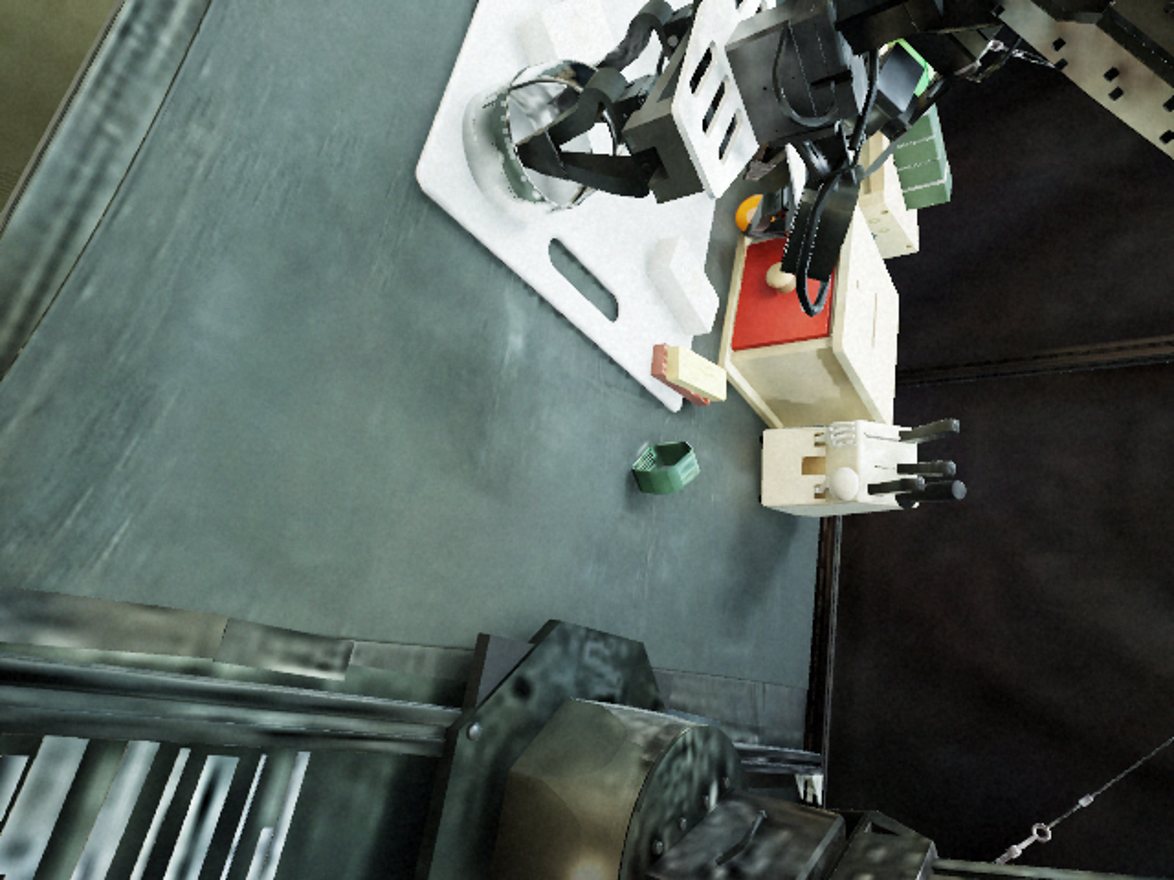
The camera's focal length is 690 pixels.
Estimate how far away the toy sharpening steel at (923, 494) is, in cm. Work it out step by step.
Real size ≈ 5.8 cm
Endpoints: (895, 500), (964, 487)
Size in pixels = √((964 - 895)² + (500 - 487)²) = 70 px
Distance from the camera = focal length · real size / size in pixels = 690 · 5.8 / 70 = 57.2 cm
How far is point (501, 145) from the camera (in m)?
0.35
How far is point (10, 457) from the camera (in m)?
0.22
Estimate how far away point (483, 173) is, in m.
0.37
